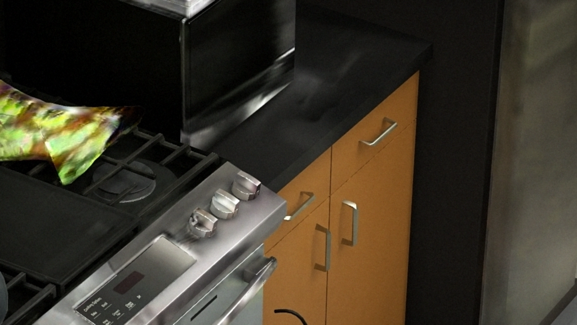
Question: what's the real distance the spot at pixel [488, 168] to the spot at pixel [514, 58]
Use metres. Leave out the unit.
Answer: 0.30

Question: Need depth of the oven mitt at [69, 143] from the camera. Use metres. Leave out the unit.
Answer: 4.16

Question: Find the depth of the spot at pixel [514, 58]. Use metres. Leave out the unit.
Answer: 4.68

